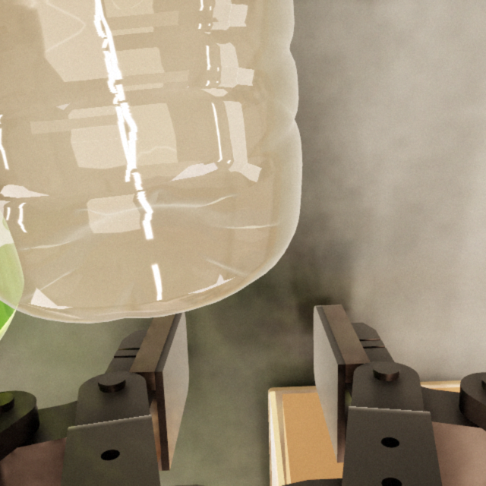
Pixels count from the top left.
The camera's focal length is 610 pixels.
the point at 374,213 distance along gripper axis ... 1.0 centimetres.
the point at 315,417 depth ... 17.0 centimetres.
the point at 374,213 up/down from approach axis (gripper frame) ... Up 3.3 centimetres.
the point at 315,417 left/right of gripper ... Right.
the point at 374,213 left or right of hand ... Right.
